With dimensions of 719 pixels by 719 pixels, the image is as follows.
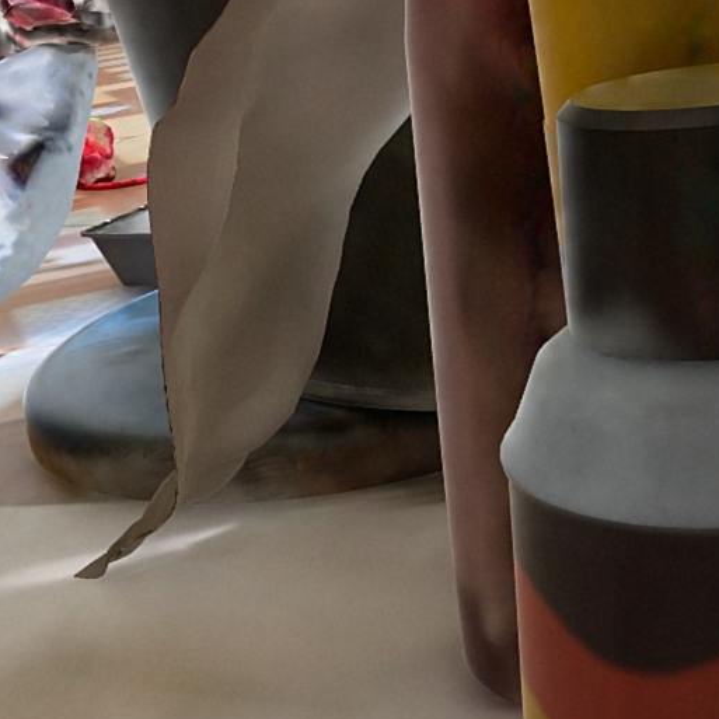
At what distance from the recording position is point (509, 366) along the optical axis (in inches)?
12.54

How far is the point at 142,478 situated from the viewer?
0.520 m

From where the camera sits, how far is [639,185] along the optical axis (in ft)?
0.587

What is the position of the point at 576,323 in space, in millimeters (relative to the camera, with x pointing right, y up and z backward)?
(30, 5, -197)

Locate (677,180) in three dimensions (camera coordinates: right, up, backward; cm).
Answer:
(4.0, 2.2, -17.6)

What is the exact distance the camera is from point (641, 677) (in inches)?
7.43

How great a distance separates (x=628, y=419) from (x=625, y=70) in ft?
0.236

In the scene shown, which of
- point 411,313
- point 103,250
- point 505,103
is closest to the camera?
point 505,103

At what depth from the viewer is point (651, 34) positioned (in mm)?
226

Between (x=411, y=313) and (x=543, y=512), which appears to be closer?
(x=543, y=512)

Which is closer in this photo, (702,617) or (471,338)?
(702,617)

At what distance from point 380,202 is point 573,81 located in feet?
0.742

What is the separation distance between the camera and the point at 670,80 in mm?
199

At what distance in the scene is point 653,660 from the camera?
18.7 cm

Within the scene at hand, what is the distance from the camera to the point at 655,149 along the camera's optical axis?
0.579 ft

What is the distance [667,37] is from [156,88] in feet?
1.035
